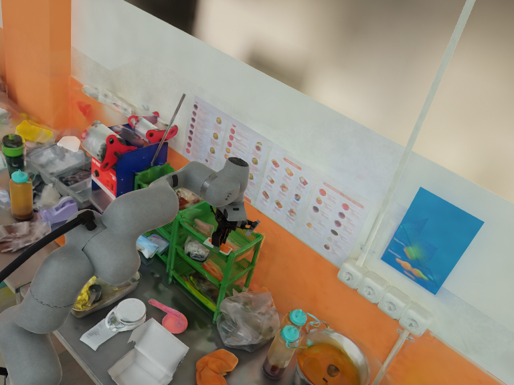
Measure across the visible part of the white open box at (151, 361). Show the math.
Actual span ≈ 17.7 cm
Edge pixels: (131, 348), (173, 375)
Apparent span = √((173 − 131)² + (375 − 348)²) = 50 px
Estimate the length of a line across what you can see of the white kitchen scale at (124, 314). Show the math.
Actual span ≈ 13.9 cm
Edge pixels: (107, 314), (145, 314)
Apparent span = 145 − 107 = 38 px
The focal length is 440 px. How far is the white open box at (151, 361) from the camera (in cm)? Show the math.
Distance from the camera = focal length × actual span ÷ apparent span = 440 × 17.7 ÷ 50 = 155.8 cm
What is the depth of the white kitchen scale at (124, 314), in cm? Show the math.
Distance from the camera = focal length × actual span ÷ apparent span = 440 × 13.9 ÷ 38 = 160.9 cm
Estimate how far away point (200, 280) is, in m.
1.847
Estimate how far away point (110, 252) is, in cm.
101.2
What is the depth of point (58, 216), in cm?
197.1
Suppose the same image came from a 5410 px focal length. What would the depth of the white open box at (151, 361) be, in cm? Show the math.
Distance from the camera = focal length × actual span ÷ apparent span = 5410 × 17.7 ÷ 50 = 1915.1 cm
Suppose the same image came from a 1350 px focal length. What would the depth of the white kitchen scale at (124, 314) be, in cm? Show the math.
Distance from the camera = focal length × actual span ÷ apparent span = 1350 × 13.9 ÷ 38 = 493.8 cm
